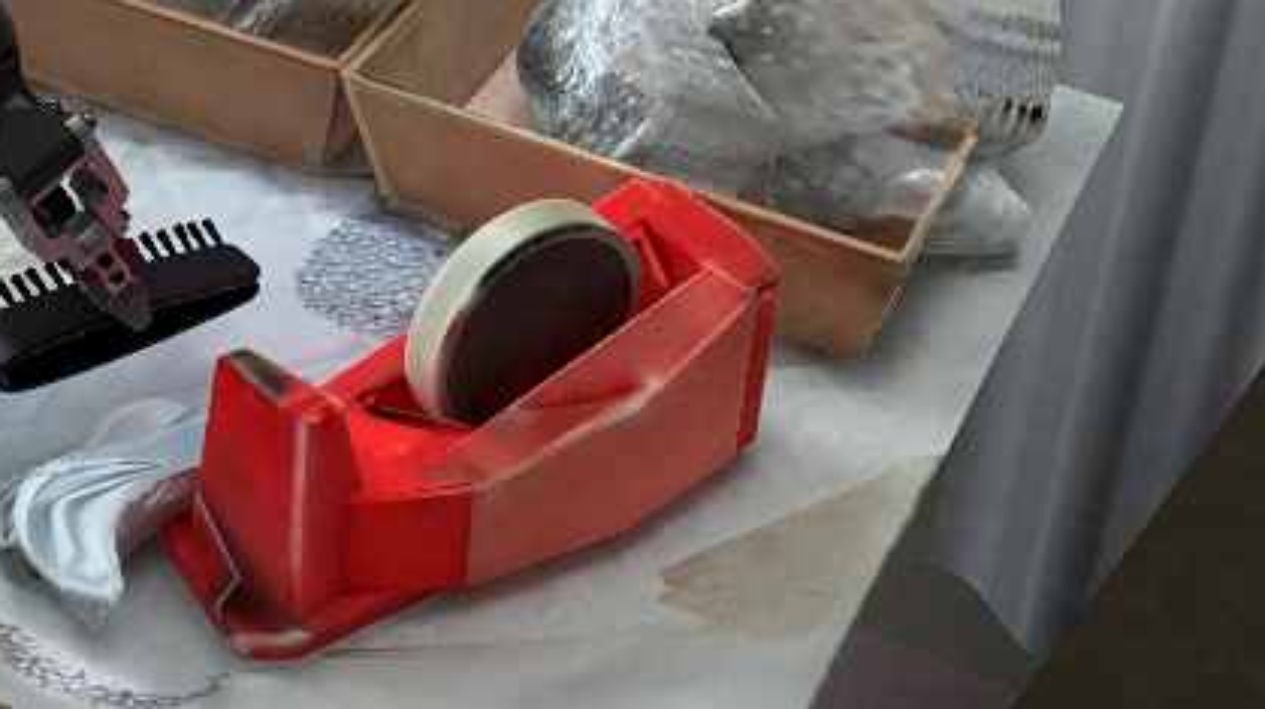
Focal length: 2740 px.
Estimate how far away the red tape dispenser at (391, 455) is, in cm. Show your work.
True span: about 23.1 cm
Edges: (164, 552), (778, 292)
Span in pixels = sqrt((778 - 164)^2 + (552 - 292)^2) = 667 px
Distance from the camera = focal length * true span / span in pixels = 2740 * 23.1 / 667 = 94.9 cm
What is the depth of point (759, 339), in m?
0.992
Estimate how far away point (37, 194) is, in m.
0.875
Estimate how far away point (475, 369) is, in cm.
94.3
